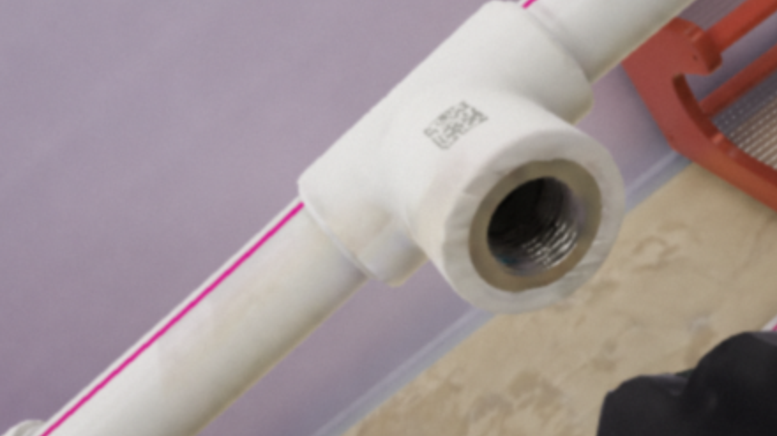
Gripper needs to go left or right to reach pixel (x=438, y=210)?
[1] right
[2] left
[1] right
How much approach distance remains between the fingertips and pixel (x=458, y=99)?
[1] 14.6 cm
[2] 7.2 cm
[2] 7.2 cm
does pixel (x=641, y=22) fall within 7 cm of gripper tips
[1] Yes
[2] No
[2] No
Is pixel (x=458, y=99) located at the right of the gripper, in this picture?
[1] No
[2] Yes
[2] Yes
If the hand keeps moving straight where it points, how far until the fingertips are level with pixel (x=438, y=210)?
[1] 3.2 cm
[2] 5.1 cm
[2] 5.1 cm
